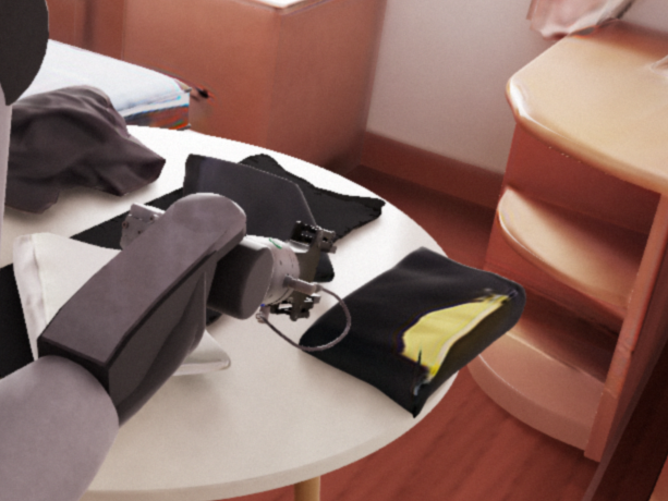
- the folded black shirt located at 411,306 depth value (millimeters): 1185
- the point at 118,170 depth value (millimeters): 1438
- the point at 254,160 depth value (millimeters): 1563
